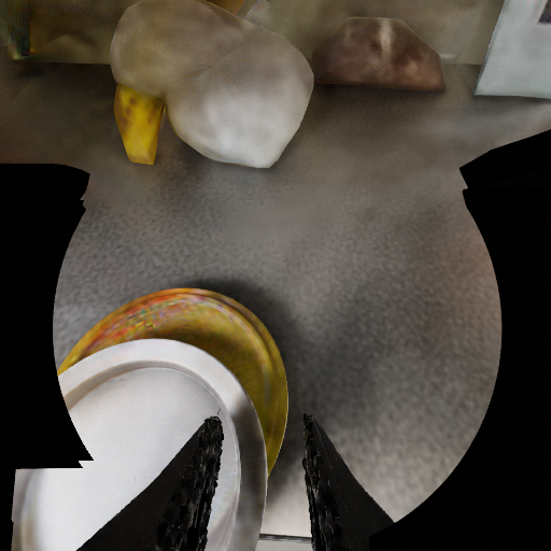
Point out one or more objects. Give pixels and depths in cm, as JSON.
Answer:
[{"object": "small yellow block", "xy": [135, 133], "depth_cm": 22.4}]

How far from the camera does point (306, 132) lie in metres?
0.255

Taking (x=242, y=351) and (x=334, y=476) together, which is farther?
(x=242, y=351)

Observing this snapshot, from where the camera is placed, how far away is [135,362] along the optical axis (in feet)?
0.391

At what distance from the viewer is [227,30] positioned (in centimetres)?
19.2

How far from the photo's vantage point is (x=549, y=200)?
0.014 metres

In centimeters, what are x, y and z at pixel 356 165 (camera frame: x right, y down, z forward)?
(7.3, -9.9, 23.3)

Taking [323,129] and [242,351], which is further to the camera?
[323,129]

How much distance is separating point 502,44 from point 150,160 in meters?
0.364

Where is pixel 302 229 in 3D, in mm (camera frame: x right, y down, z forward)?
(21, -35, 197)

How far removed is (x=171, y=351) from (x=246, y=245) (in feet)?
0.308

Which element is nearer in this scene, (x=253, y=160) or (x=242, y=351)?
(x=242, y=351)

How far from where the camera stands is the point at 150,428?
0.372 ft

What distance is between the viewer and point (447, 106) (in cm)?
27.9

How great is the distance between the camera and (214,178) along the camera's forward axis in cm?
22.4

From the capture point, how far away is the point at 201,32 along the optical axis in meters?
0.185

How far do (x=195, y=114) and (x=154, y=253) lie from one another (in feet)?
0.403

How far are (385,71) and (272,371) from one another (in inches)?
12.93
